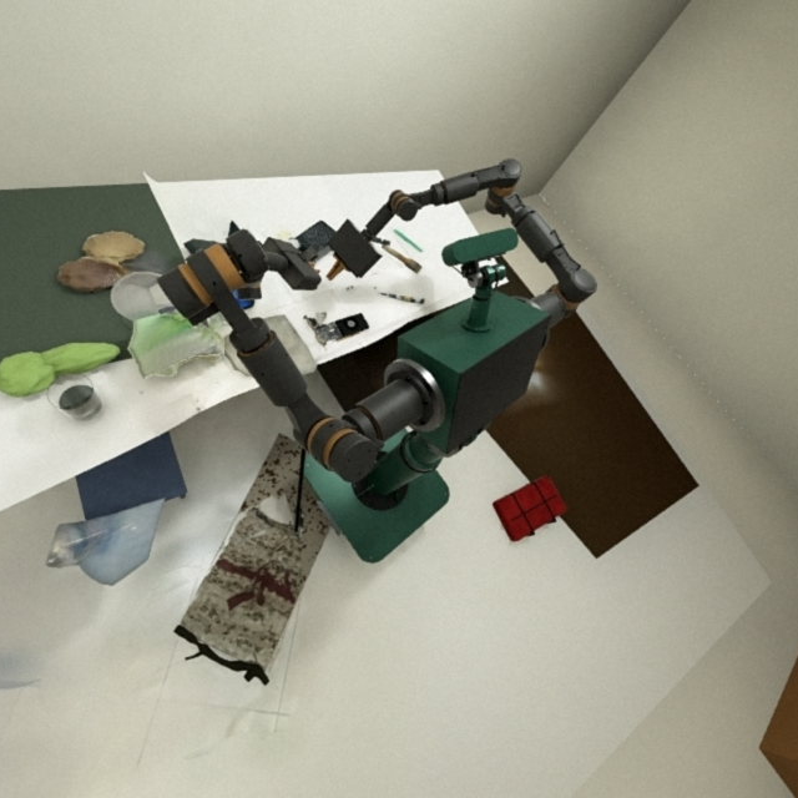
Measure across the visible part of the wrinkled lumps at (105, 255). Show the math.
True span ≈ 22.0 cm
Edge pixels: (73, 288), (128, 233)
Span in the image = √((128 - 73)² + (288 - 233)²) = 78 px
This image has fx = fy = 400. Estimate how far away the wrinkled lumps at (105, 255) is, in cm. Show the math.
Depth = focal length · true span / span in the image = 400 · 22.0 / 78 = 112.8 cm
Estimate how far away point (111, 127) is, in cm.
119.3
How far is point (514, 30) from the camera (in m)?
1.734
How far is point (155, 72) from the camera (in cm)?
113.7
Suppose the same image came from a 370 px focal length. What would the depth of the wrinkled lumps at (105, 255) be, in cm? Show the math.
Depth = focal length · true span / span in the image = 370 · 22.0 / 78 = 104.4 cm
